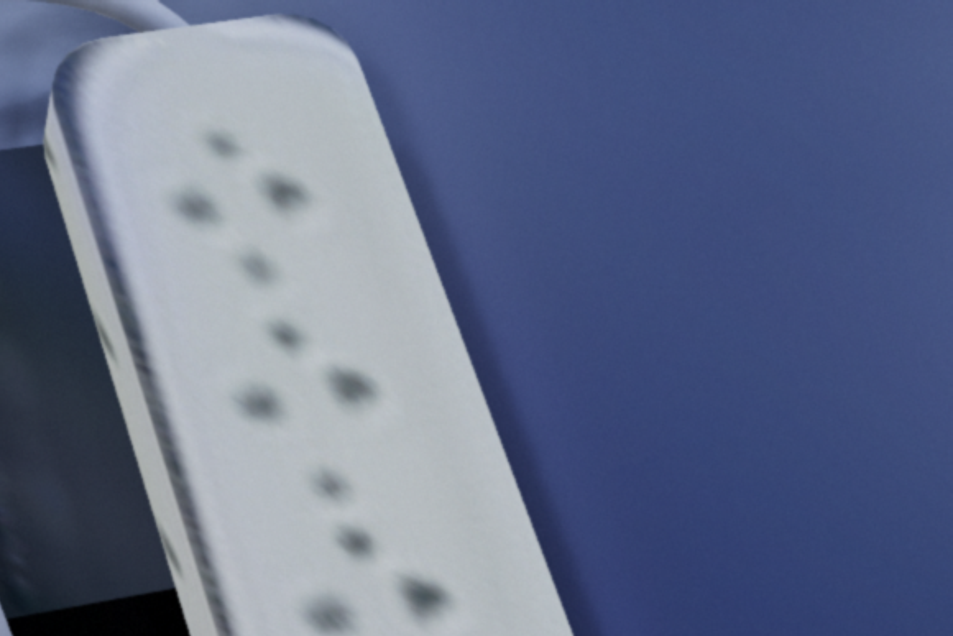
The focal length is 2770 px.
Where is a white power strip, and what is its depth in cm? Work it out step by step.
Position in the image: (395, 544)
Edge pixels: (129, 436), (461, 335)
Size in pixels = √((461 − 129)² + (436 − 335)²) = 347 px
Real size ≈ 6.0 cm
Depth = focal length × real size ÷ size in pixels = 2770 × 6.0 ÷ 347 = 47.9 cm
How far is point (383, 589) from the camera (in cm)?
45.5
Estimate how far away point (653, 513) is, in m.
0.499
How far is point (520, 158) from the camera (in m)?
0.535
